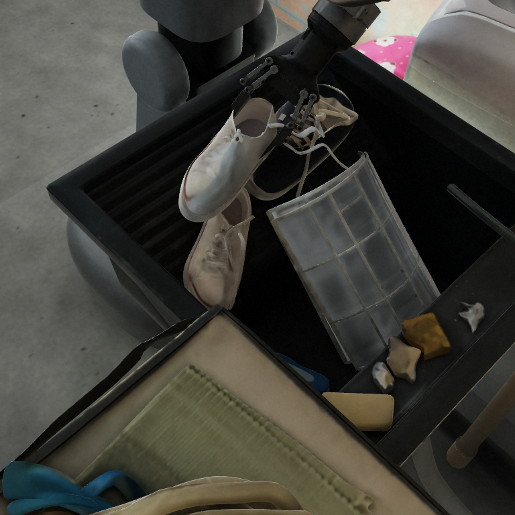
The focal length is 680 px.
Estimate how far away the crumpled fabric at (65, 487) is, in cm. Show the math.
True size ≈ 12.0 cm
Opposite edges: (2, 487), (141, 487)
Size in pixels = 141 - 2 = 139 px
Depth = focal length × true size / size in pixels = 680 × 12.0 / 139 = 58.7 cm
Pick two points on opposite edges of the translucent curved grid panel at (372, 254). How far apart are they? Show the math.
True size ≈ 19.9 cm
Opposite edges: (310, 291), (408, 234)
Size in pixels = √((408 - 310)² + (291 - 234)²) = 113 px
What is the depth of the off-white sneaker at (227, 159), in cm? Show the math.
True size ≈ 7.6 cm
Opposite edges: (208, 144), (250, 177)
Size in pixels = √((250 - 208)² + (177 - 144)²) = 53 px
Depth = focal length × true size / size in pixels = 680 × 7.6 / 53 = 97.5 cm
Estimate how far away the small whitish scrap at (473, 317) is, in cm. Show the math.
True size ≈ 2.9 cm
Opposite edges: (460, 317), (482, 318)
Size in pixels = √((482 - 460)² + (318 - 317)²) = 22 px
Depth = focal length × true size / size in pixels = 680 × 2.9 / 22 = 89.6 cm
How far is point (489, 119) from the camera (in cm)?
109.2
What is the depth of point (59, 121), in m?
2.28
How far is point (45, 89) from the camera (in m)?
2.36
